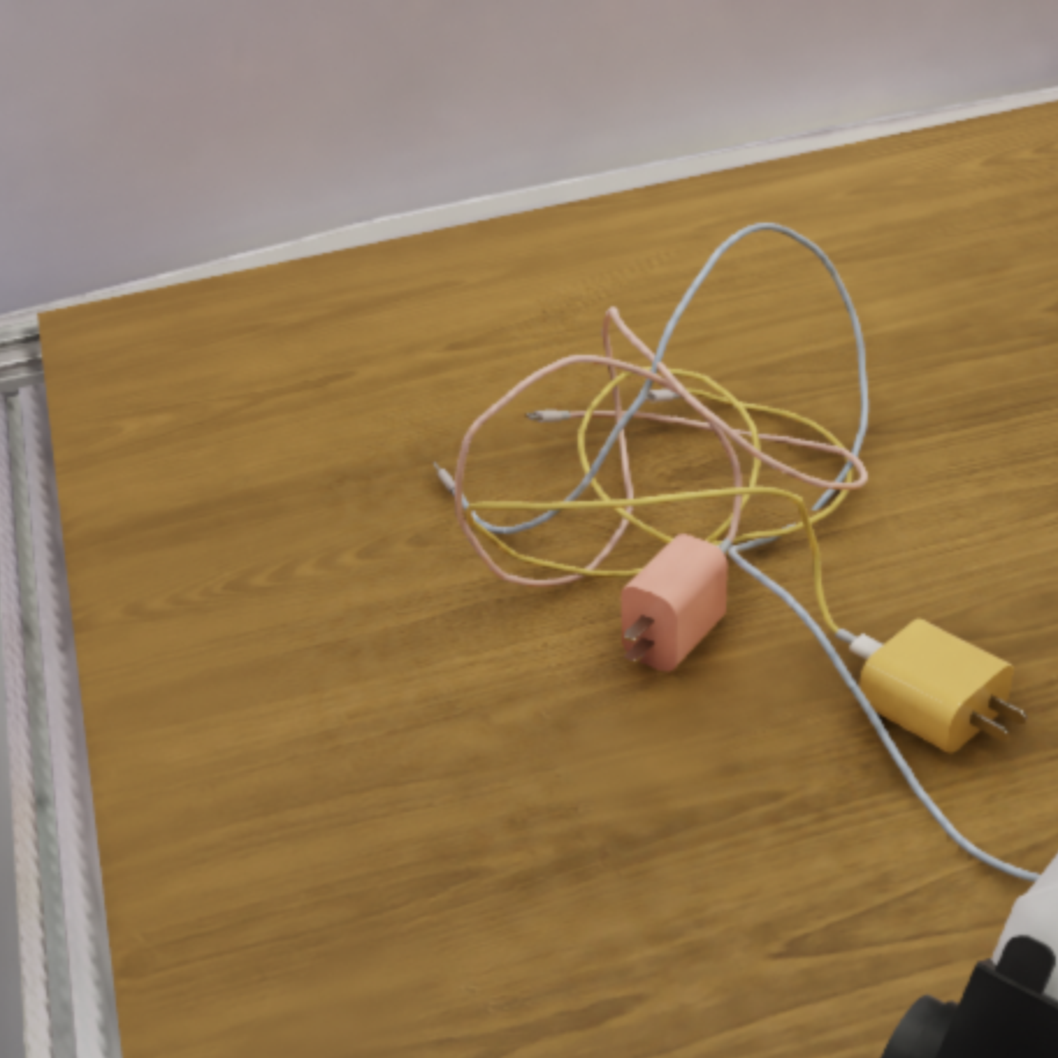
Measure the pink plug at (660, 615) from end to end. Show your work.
Physical size: about 6.0 cm
Endpoints: (626, 650), (723, 553)
Size in the image = sqrt((723 - 626)^2 + (650 - 553)^2) = 137 px
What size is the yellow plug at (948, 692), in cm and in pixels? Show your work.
Physical size: about 5.6 cm
Endpoints: (872, 653), (995, 716)
Size in the image = sqrt((995 - 872)^2 + (716 - 653)^2) = 138 px
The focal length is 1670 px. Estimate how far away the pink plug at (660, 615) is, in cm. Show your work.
Depth = focal length * physical size / size in the image = 1670 * 6.0 / 137 = 73.1 cm
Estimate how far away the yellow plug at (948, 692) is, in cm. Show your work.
Depth = focal length * physical size / size in the image = 1670 * 5.6 / 138 = 67.8 cm
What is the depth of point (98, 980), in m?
0.66
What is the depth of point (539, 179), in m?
1.10
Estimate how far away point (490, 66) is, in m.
1.05
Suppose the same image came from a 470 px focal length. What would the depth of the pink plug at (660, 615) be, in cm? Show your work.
Depth = focal length * physical size / size in the image = 470 * 6.0 / 137 = 20.6 cm
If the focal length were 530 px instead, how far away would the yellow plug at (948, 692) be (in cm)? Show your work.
Depth = focal length * physical size / size in the image = 530 * 5.6 / 138 = 21.5 cm
